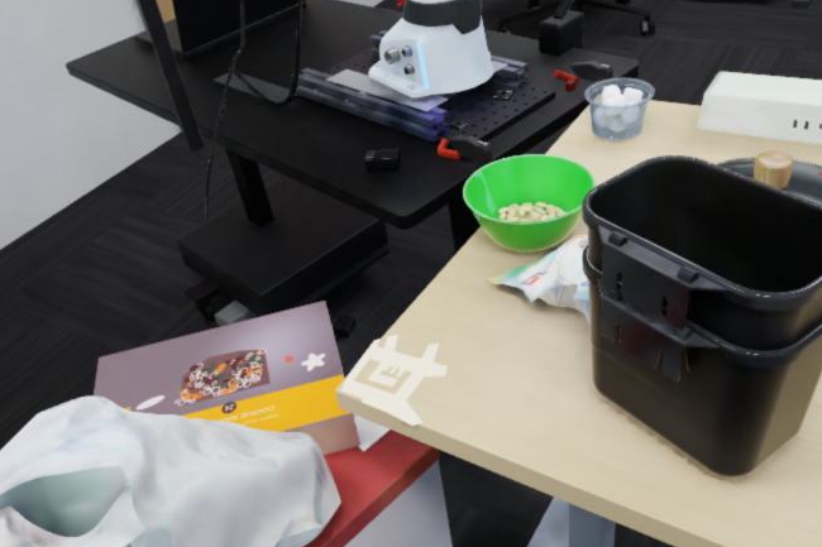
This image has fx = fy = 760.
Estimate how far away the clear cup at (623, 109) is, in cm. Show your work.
Physical size ~ 7.7 cm
Edge pixels: (590, 109), (647, 109)
Size in pixels = 647 - 590 = 57 px
Distance = focal length * physical size / size in pixels = 760 * 7.7 / 57 = 102.7 cm
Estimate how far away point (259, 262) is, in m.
2.05
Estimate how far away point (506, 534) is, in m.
1.52
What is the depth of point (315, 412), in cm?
97.2
